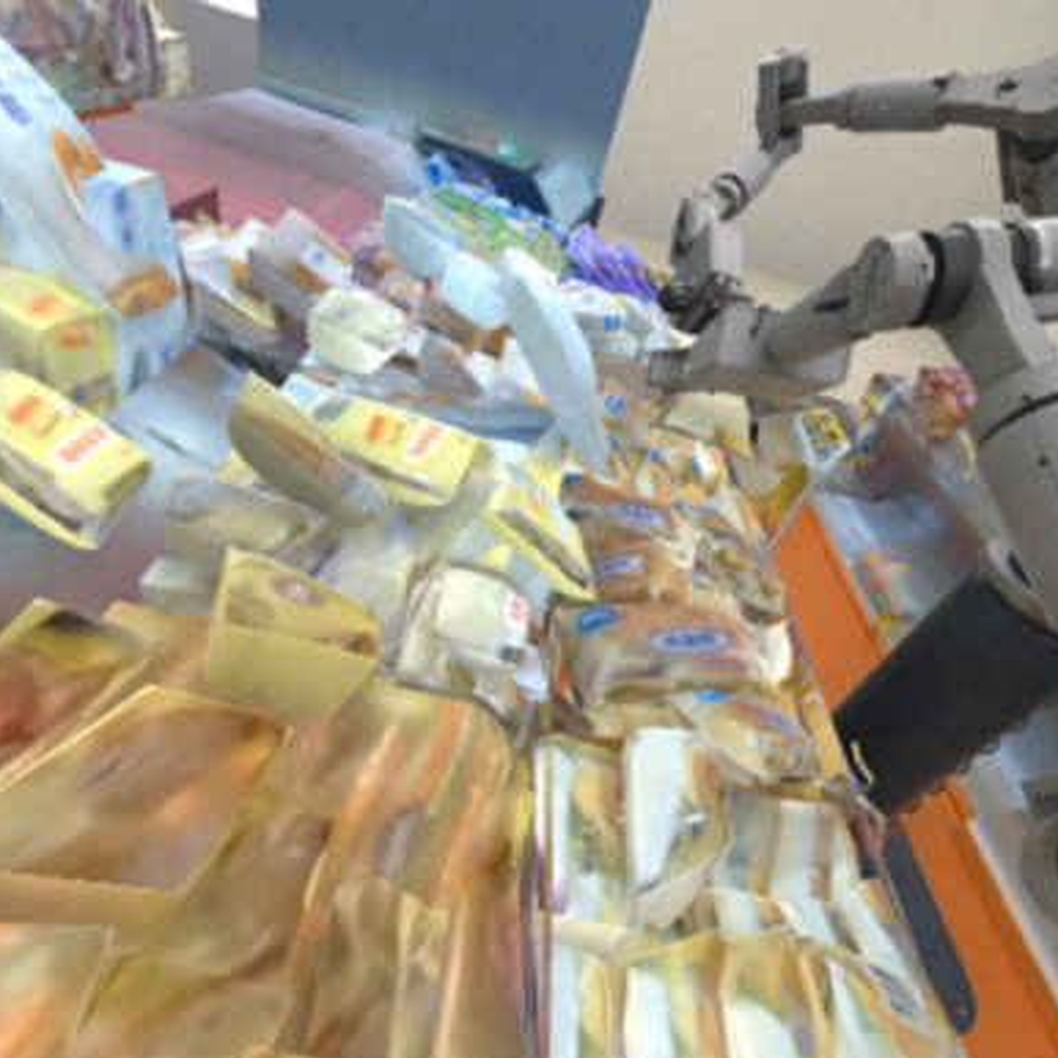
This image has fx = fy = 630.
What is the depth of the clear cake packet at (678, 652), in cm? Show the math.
True size ~ 14.9 cm
Edges: (563, 659), (758, 648)
Size in pixels = sqrt((758 - 563)**2 + (659 - 648)**2) = 195 px
Depth = focal length * true size / size in pixels = 630 * 14.9 / 195 = 48.1 cm
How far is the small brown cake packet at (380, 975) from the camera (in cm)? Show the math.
True size ~ 4.7 cm
Edges: (321, 963), (436, 987)
Size in pixels = sqrt((436 - 321)**2 + (987 - 963)**2) = 117 px
Depth = focal length * true size / size in pixels = 630 * 4.7 / 117 = 25.3 cm
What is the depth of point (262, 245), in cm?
53.1
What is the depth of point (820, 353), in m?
0.396
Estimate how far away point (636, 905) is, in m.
0.331
